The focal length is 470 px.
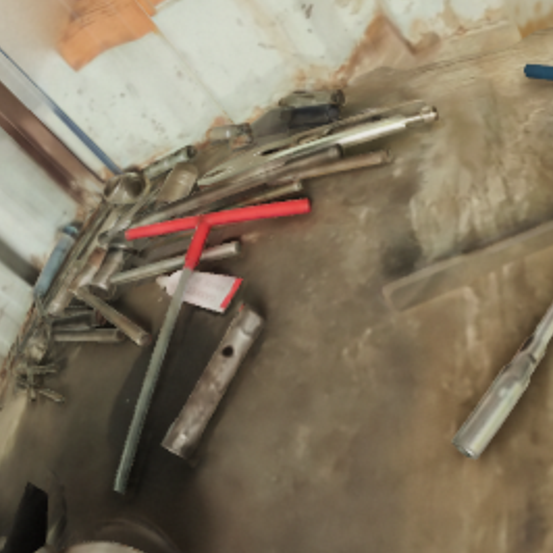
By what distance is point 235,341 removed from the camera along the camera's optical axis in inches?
11.14

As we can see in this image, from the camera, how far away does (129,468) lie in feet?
0.91

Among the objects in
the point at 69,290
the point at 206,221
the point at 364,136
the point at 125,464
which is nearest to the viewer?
the point at 125,464

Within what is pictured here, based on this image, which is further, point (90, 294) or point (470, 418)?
point (90, 294)

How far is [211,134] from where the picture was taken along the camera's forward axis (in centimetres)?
54.6

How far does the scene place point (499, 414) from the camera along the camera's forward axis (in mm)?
174

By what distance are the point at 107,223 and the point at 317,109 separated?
311 mm

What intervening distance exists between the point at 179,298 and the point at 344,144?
179mm

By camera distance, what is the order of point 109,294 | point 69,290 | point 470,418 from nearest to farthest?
point 470,418
point 109,294
point 69,290

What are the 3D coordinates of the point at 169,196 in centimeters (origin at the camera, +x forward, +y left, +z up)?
(46.3, 10.8, 8.3)

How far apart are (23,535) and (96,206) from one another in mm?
502

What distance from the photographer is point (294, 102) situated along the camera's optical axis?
472 millimetres

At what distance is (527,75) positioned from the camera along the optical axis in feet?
1.07

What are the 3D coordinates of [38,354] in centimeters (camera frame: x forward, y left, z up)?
(45.5, 25.7, -7.5)

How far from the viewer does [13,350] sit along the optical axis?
1.673 ft

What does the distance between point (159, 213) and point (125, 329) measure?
4.94 inches

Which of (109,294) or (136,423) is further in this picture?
(109,294)

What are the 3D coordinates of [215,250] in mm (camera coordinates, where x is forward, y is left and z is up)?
(374, 49, 21)

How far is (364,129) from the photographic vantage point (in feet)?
1.19

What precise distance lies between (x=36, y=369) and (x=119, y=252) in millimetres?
150

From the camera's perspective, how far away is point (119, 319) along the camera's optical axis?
39.0 cm

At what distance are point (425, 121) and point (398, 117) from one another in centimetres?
2.2

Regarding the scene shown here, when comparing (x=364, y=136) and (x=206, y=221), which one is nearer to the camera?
(x=364, y=136)
